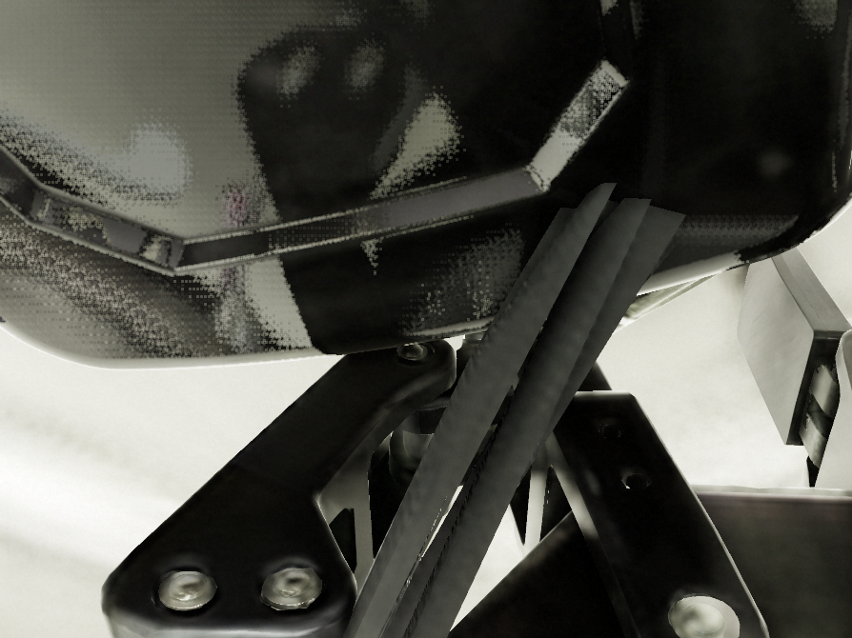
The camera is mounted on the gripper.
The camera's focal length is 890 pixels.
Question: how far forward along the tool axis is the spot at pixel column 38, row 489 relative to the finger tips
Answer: About 1.5 cm.

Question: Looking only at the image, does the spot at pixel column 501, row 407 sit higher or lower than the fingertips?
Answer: Lower.

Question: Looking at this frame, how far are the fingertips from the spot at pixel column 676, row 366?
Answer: About 3.1 cm.

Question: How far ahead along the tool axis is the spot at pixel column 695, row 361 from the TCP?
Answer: About 1.1 cm.

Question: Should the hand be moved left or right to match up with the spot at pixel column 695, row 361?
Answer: Right.

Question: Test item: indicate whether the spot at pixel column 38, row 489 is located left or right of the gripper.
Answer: Left.

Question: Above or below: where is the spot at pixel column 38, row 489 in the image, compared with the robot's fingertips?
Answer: Below.

